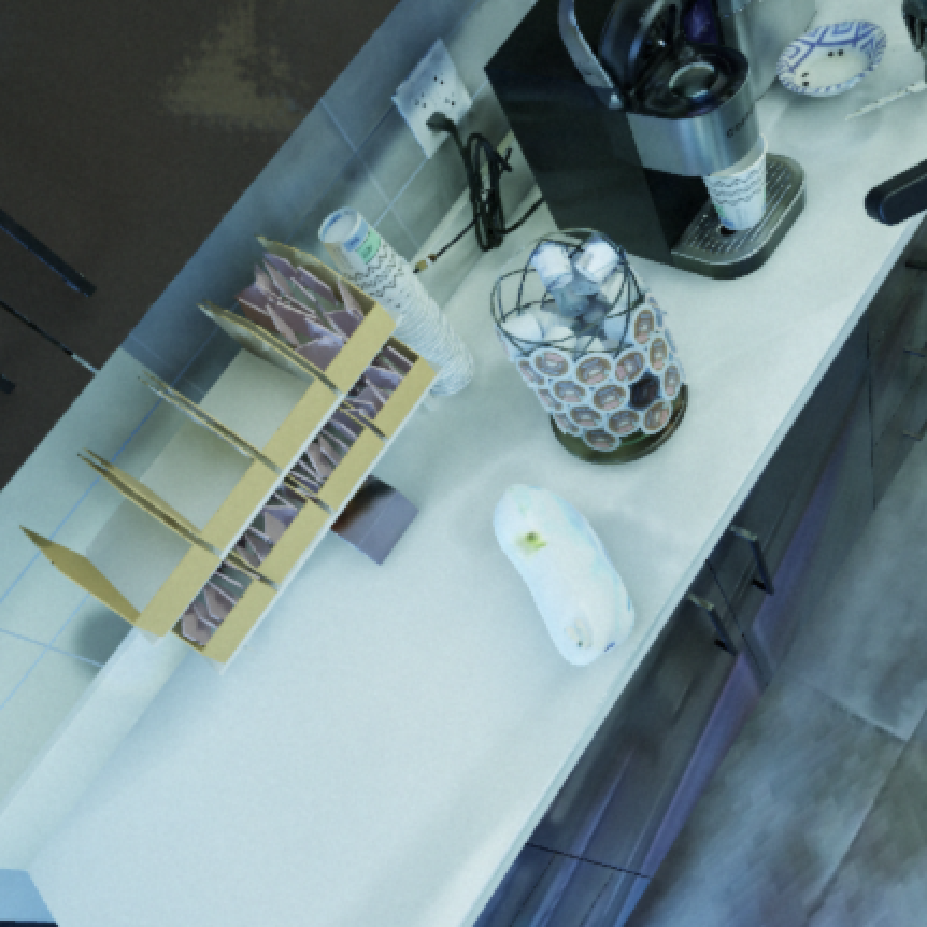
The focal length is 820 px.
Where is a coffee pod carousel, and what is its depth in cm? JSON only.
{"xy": [553, 362], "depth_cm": 92.2}
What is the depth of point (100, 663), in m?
1.196
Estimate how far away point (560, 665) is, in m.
1.012
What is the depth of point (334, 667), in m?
1.152
